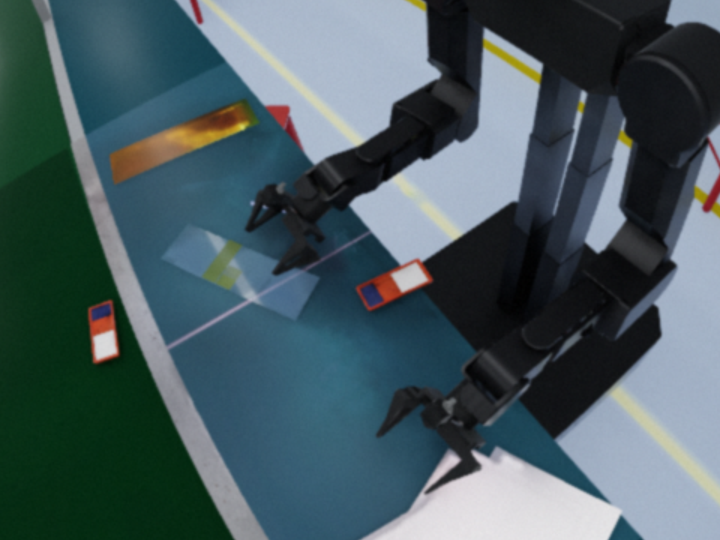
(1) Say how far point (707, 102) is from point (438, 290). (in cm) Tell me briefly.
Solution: The direct distance between point (707, 102) and point (438, 290) works out to 106.6 cm.
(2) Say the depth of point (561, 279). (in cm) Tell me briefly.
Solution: The depth of point (561, 279) is 116.6 cm.
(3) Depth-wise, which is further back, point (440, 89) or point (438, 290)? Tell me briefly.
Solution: Looking at point (440, 89) and point (438, 290), the one further back is point (438, 290).
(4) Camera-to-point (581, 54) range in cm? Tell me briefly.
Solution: Measured from the camera, point (581, 54) is 56.9 cm away.
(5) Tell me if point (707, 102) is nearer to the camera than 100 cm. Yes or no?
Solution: yes
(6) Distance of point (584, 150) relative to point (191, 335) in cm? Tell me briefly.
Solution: The actual distance between point (191, 335) and point (584, 150) is close to 73.4 cm.
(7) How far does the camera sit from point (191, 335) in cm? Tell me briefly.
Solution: The z-distance from the camera to point (191, 335) is 93.2 cm.
